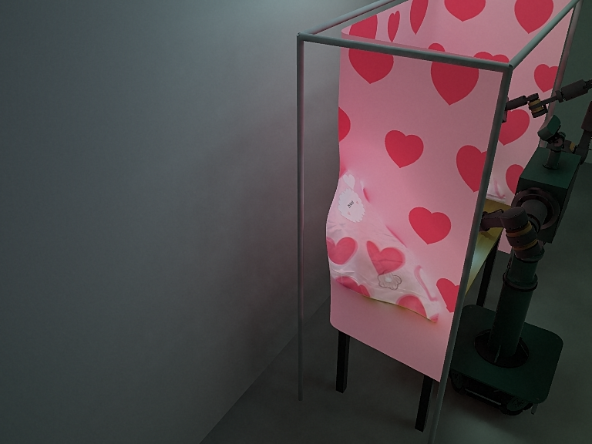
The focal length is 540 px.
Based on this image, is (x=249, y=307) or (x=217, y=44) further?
(x=249, y=307)

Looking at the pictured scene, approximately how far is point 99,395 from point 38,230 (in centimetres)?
67.0

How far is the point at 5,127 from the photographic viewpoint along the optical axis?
1257 millimetres

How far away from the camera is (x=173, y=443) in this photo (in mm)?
2284

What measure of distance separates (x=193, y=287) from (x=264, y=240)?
46.7 cm

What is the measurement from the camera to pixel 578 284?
3.40 m

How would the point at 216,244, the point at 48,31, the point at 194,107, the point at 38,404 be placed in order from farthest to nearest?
the point at 216,244 > the point at 194,107 > the point at 38,404 > the point at 48,31

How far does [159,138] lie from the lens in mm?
1694

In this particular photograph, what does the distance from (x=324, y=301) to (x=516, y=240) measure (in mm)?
1618

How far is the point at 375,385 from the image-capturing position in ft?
9.00

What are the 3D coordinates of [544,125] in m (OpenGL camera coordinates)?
(0.924, 0.360, -2.017)

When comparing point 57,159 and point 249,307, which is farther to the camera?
point 249,307

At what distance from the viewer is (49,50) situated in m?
1.29

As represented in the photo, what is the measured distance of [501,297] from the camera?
242.8 centimetres

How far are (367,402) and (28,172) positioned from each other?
194.2cm

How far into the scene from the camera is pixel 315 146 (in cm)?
260.2

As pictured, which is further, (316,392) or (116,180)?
(316,392)

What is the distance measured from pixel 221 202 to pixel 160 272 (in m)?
0.36

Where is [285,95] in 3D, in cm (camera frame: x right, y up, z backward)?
(-4.3, 52.4, -224.3)

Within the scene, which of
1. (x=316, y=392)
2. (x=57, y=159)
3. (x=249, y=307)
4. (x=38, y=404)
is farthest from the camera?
(x=316, y=392)

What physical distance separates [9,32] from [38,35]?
0.234 feet

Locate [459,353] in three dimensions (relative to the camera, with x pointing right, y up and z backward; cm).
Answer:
(78.7, -63.1, -260.5)

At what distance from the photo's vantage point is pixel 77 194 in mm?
1487
